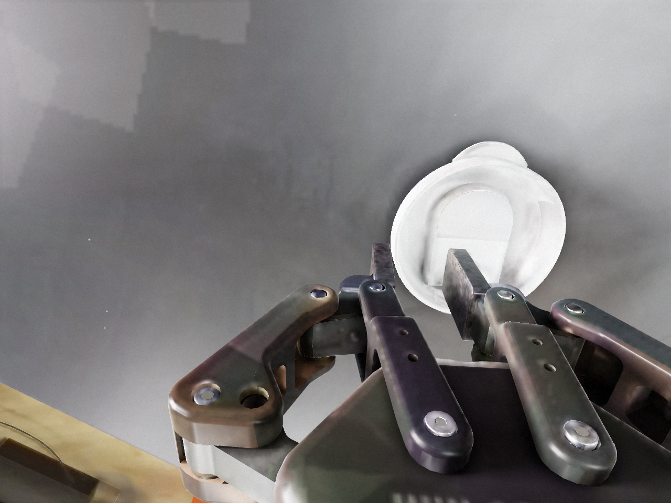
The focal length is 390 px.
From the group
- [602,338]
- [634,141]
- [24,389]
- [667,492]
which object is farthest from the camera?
[24,389]

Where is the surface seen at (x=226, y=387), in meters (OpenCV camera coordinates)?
(-0.023, 0.029, 0.083)

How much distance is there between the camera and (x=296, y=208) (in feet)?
0.718

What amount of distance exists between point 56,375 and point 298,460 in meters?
0.282

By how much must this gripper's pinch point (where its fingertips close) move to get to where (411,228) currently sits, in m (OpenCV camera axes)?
(0.007, -0.019, 0.048)

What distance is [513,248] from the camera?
8.72 inches

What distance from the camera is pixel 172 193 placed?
0.218 m

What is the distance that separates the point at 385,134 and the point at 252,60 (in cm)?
7.4

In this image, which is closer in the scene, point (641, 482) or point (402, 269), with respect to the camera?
point (641, 482)

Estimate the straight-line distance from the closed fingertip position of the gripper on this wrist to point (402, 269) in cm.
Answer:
4.3

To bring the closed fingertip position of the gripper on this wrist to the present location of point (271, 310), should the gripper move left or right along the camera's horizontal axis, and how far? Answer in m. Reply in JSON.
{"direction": "left", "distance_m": 0.053}

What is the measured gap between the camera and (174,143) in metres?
0.207

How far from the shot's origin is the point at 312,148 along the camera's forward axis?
0.205 metres

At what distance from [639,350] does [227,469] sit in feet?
0.341

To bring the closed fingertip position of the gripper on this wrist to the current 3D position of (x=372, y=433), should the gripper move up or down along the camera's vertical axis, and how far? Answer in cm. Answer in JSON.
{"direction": "down", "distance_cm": 2.9}

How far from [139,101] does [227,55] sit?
0.052 meters

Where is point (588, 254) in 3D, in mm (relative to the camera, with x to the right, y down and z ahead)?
(144, 2, 224)

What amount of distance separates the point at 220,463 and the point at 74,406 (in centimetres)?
27.4

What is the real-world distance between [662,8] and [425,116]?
11.0 centimetres

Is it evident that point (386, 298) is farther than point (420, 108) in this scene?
No

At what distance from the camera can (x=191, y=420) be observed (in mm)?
77

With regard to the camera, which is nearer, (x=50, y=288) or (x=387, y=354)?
(x=387, y=354)

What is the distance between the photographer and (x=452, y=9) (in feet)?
0.582

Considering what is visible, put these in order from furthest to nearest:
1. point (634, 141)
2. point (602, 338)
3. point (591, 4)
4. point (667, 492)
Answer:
point (634, 141), point (591, 4), point (602, 338), point (667, 492)

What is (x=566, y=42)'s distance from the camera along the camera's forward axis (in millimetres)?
181

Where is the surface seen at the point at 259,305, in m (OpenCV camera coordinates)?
(-0.047, 0.034, 0.245)

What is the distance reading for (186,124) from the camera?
20.2 cm
